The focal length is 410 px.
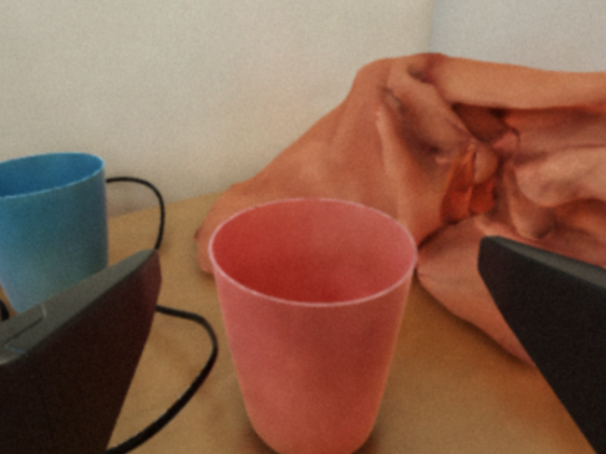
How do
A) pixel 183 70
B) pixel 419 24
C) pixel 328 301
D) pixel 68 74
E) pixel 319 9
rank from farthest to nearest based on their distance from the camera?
pixel 419 24
pixel 319 9
pixel 183 70
pixel 68 74
pixel 328 301

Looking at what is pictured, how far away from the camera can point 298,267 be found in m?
0.202

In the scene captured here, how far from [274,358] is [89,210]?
0.480 feet

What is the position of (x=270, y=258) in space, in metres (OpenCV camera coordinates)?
(-0.017, 0.013, 0.195)

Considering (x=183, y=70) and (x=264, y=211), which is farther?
(x=183, y=70)

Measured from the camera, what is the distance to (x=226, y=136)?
1.373 ft

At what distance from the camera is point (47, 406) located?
63 millimetres

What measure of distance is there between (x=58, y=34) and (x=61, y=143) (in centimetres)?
9.0

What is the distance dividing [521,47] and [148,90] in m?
0.416

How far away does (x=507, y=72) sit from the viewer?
0.268 m

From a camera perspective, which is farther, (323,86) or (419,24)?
(419,24)

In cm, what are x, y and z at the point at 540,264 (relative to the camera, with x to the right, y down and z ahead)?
(4.9, 0.7, 9.2)

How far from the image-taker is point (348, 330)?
0.129 meters

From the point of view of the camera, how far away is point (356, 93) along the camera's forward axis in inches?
11.40

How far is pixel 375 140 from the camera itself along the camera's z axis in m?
0.261

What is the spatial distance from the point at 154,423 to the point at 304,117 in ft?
1.285

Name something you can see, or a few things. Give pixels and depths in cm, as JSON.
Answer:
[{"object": "black cable", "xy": [127, 445], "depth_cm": 13.3}, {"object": "red cup", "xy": [303, 353], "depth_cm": 13.3}, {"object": "blue cup", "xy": [40, 195], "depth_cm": 19.1}]

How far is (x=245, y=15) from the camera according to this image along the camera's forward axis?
377mm
